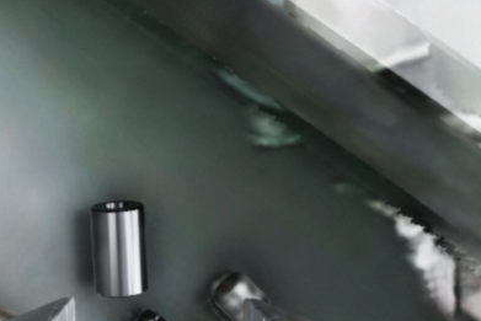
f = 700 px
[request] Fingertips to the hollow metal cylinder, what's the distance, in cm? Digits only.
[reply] 6.0
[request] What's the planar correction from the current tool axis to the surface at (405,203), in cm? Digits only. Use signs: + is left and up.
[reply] (-7.3, 0.8)
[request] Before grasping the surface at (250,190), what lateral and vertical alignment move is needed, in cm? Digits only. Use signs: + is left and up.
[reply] (-2.7, 1.1)
